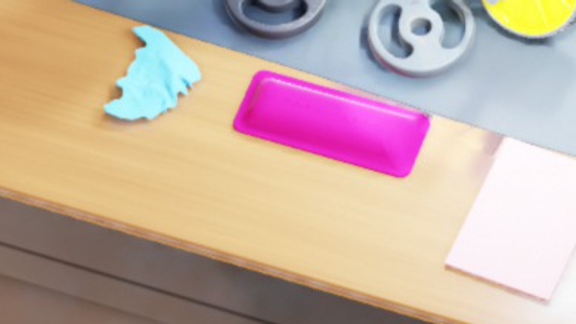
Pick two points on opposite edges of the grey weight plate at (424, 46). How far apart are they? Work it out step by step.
True span ≈ 14.4 cm
Edge pixels: (367, 39), (473, 39)
Span in pixels = 473 - 367 = 106 px
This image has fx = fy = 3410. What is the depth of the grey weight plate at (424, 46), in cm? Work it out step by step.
Depth = focal length * true span / span in pixels = 3410 * 14.4 / 106 = 463.2 cm
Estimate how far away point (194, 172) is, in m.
4.56
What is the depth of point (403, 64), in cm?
459.6
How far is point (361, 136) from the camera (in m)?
4.54
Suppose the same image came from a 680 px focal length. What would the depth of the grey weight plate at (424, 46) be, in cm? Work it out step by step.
Depth = focal length * true span / span in pixels = 680 * 14.4 / 106 = 92.4 cm
